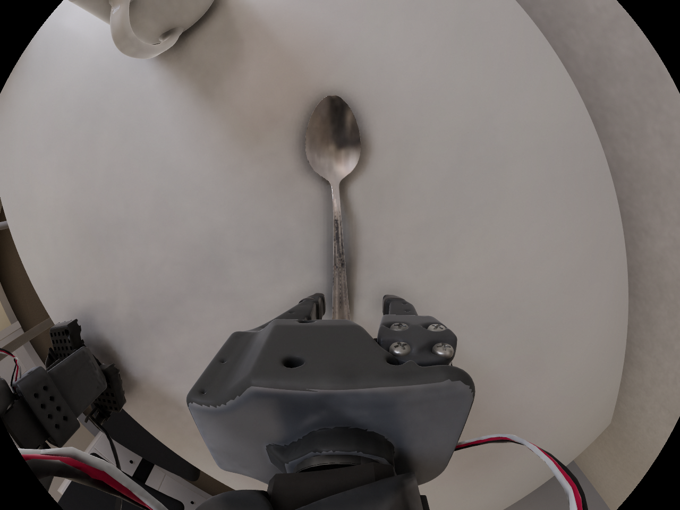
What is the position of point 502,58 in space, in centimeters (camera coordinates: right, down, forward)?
(12.6, -15.3, 13.2)

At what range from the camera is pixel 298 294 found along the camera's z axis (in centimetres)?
16.8

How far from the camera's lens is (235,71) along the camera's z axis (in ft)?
0.429

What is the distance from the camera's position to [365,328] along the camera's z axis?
0.176m

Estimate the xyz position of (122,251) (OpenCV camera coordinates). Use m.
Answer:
(-0.171, -0.003, 0.154)

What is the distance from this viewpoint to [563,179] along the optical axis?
0.513 ft

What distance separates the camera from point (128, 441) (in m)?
0.546

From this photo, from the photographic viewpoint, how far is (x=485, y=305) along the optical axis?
177 mm

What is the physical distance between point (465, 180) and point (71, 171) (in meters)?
0.325

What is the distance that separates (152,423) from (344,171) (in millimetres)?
330

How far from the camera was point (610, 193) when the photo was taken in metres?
0.161

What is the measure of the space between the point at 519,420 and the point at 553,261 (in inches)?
8.32

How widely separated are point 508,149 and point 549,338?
19.0cm

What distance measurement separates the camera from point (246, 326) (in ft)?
0.563

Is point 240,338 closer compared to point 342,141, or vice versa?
point 240,338

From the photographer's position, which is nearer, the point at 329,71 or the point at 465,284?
the point at 329,71

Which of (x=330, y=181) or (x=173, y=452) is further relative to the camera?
(x=173, y=452)

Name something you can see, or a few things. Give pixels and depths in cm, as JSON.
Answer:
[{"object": "silver spoon", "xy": [323, 152], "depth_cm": 14.5}]
